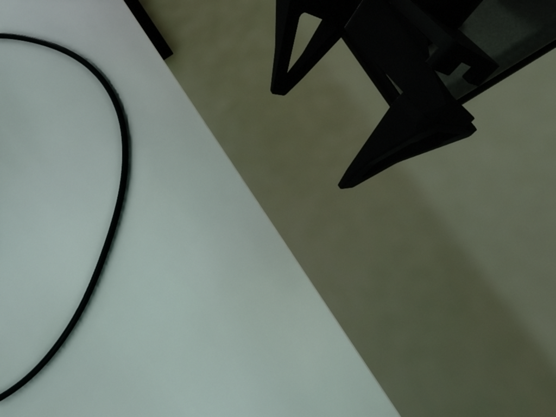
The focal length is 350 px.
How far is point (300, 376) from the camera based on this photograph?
0.289 meters

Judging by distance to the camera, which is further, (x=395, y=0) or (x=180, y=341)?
(x=180, y=341)

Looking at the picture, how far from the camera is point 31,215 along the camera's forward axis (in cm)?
32.6

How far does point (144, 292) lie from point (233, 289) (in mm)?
79

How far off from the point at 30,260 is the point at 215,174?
18.8cm

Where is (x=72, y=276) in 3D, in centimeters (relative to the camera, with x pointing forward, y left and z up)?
(31.5, 18.5, -6.1)

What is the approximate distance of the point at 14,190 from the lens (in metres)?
0.330

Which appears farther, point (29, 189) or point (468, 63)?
point (29, 189)

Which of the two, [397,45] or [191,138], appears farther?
[191,138]

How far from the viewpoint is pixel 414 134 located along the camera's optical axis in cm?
16.1

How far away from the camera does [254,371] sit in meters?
0.292

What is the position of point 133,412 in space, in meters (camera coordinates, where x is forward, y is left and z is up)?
(0.296, 0.122, -0.172)

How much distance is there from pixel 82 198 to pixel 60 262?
0.060 meters

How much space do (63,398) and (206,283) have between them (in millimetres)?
158

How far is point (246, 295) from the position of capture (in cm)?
30.0

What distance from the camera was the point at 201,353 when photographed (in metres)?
0.298

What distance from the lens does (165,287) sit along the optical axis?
30.7 centimetres
